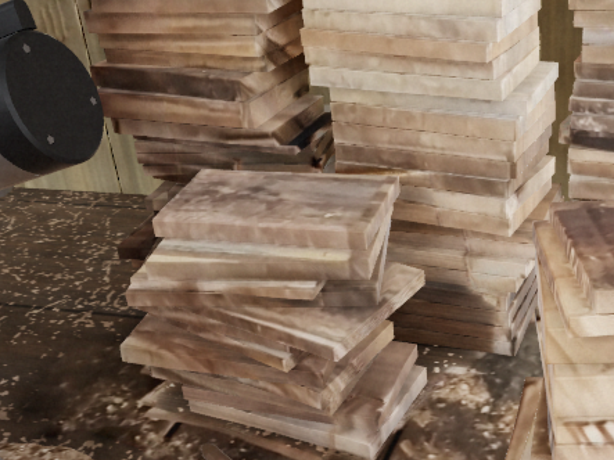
[request] Quick sanity check: the point at column 302, row 180 more than 30 cm out from the camera? True or false?
[reply] true
[request] Identify the one closer to the camera: the point at column 186, row 124 or the point at column 200, row 243.
[reply] the point at column 200, row 243
[request] For the log: distance between the point at column 200, row 243 and the point at column 435, row 438? Answer in cm.
[reply] 20.7 cm
[request] Work out how far the point at column 3, row 266 is from the point at column 186, row 124. Answer in cm.
[reply] 32.0 cm
[request] How far back is the point at column 3, row 266 relative to the point at column 115, row 27, as seen by the camera? Answer in cm.
[reply] 22.4 cm
[request] distance camera the point at column 402, row 452
Answer in cm.
[reply] 58.4 cm
[request] what is distance of the point at column 435, row 438 to the camera
Answer in cm.
[reply] 59.2 cm
[request] Distance of the point at column 115, row 27 relative to the point at column 402, row 452? Answer in cm.
[reply] 38.1 cm
